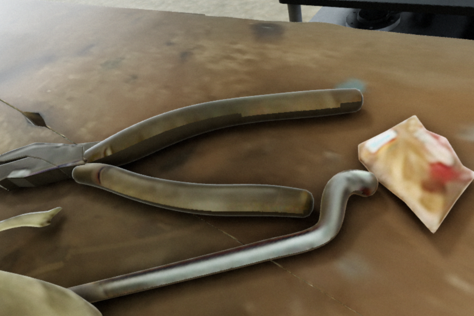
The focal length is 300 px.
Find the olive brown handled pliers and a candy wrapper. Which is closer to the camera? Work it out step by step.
Olive brown handled pliers: pixel (197, 121), depth ≈ 15.7 cm
Candy wrapper: pixel (406, 150), depth ≈ 12.4 cm
Comparison: 12.4 < 15.7
Answer: candy wrapper
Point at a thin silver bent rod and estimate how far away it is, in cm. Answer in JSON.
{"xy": [337, 190], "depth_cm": 11.2}
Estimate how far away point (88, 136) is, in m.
0.197
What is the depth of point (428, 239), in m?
0.106
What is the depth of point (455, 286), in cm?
9.5
